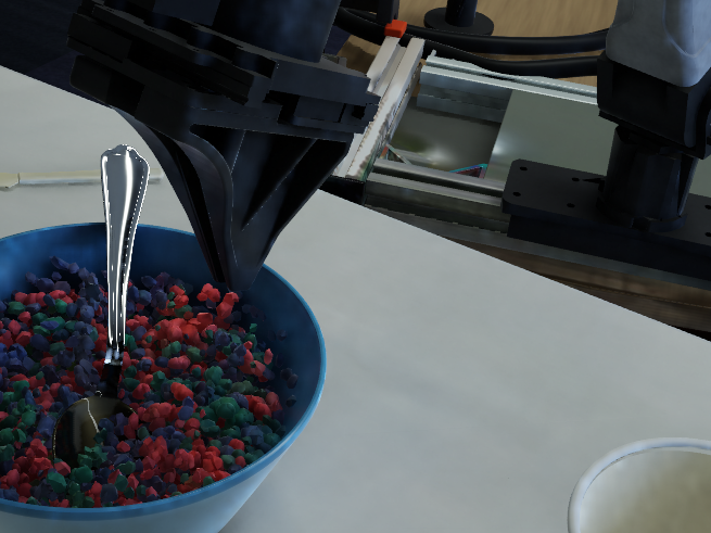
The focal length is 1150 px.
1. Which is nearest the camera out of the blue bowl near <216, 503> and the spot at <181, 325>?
the blue bowl near <216, 503>
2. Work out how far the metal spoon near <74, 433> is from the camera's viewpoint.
45.3 cm
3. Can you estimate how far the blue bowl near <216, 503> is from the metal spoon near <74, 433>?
8.0 cm
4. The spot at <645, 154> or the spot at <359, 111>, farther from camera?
the spot at <645, 154>
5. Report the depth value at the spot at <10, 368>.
47.9 cm
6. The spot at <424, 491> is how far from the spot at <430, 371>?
8.0 cm
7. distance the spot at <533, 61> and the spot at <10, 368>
70.4 cm
